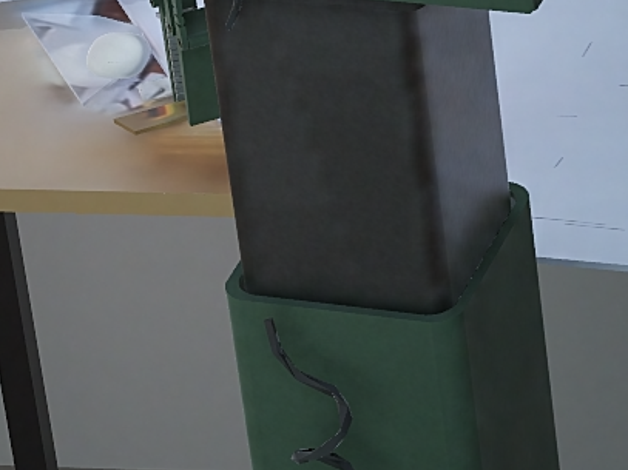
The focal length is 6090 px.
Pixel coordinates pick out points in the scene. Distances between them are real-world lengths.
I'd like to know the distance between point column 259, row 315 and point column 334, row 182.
0.11 meters
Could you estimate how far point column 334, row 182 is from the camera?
3.44 meters
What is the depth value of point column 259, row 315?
3.50 meters
